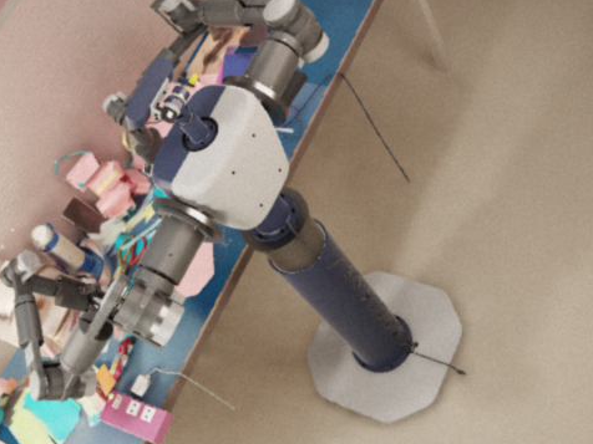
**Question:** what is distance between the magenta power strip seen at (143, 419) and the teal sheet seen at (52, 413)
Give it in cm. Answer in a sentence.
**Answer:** The actual distance between the magenta power strip seen at (143, 419) and the teal sheet seen at (52, 413) is close to 34 centimeters.

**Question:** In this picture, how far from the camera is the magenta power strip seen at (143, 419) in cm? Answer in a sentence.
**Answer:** From the viewpoint of this photo, the magenta power strip seen at (143, 419) is 217 centimeters away.

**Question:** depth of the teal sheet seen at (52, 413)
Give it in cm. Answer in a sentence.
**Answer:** The camera sees the teal sheet seen at (52, 413) at a depth of 235 centimeters.

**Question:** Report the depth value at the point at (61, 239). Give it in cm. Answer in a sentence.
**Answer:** The camera sees the point at (61, 239) at a depth of 246 centimeters.

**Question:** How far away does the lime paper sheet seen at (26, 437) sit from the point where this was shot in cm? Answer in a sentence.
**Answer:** Relative to the camera, the lime paper sheet seen at (26, 437) sits at a depth of 235 centimeters.

